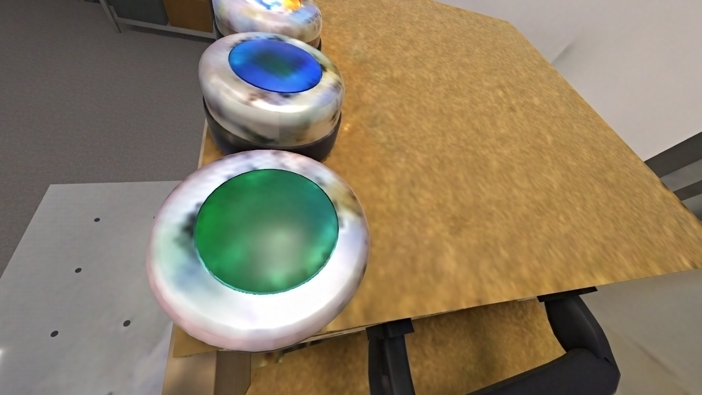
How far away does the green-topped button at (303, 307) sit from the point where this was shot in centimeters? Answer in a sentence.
The distance between the lens and the green-topped button at (303, 307) is 6.7 cm.
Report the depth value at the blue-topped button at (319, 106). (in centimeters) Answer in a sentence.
The blue-topped button at (319, 106) lies at roughly 11.1 cm from the camera.
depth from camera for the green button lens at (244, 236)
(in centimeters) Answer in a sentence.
The distance between the camera and the green button lens at (244, 236) comes out to 7.0 cm.
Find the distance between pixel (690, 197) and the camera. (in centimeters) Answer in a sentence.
The distance from the camera to pixel (690, 197) is 24.8 cm.
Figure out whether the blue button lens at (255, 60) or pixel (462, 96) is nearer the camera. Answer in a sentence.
In this photo, of pixel (462, 96) and the blue button lens at (255, 60), the one closer to the camera is the blue button lens at (255, 60).
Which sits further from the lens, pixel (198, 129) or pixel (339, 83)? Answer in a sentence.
Depth comparison of pixel (339, 83) and pixel (198, 129): the farther is pixel (198, 129).
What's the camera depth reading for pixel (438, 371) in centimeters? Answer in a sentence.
The distance from the camera to pixel (438, 371) is 31.0 cm.
